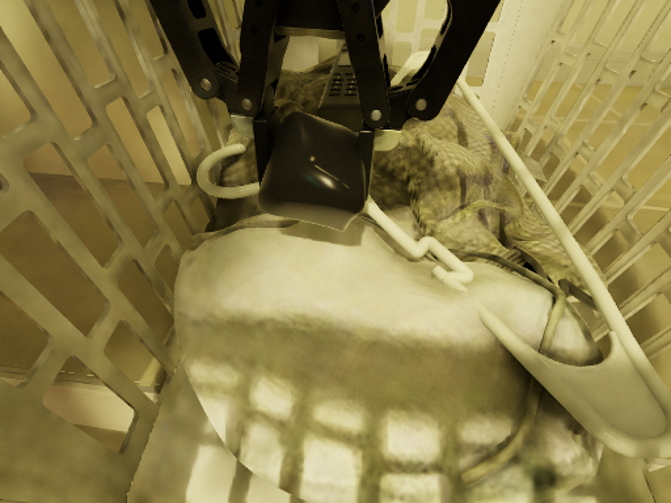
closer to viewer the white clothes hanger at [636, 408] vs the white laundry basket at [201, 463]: white clothes hanger
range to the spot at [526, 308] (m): 0.18
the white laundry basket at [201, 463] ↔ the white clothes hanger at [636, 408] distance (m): 0.22
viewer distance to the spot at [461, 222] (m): 0.26
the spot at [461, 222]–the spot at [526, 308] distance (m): 0.09
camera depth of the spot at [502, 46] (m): 0.43
